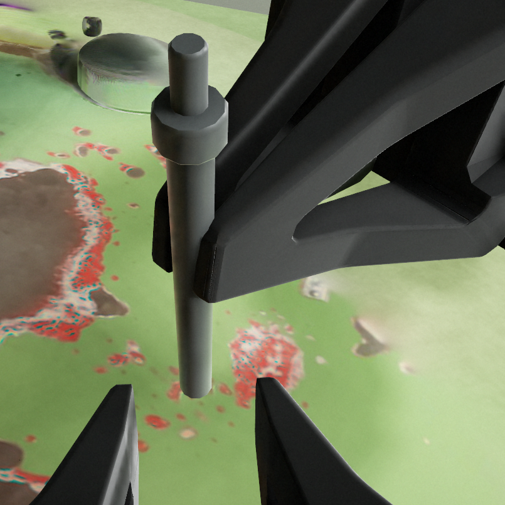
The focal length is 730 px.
Prompt: Is point [485, 187] less than 10 centimeters from where the fingers end? (yes/no)
Response: Yes.

